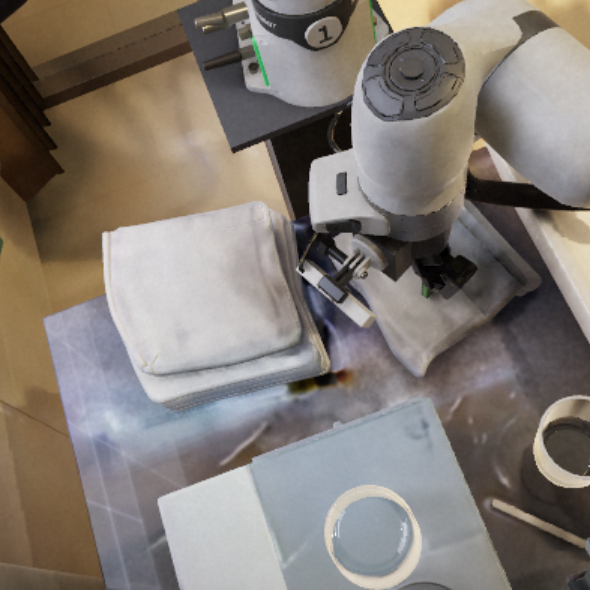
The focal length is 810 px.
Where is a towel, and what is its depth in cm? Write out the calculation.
Position in the image: (231, 295)
Endpoints: (109, 309), (284, 275)
Size in the image = √((284 - 109)² + (309 - 275)²) = 178 px
Physical size ≈ 18.0 cm
Depth = focal length · physical size / size in the image = 810 · 18.0 / 178 = 81.9 cm
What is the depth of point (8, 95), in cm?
155.1
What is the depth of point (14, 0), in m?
0.489
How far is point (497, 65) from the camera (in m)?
0.568
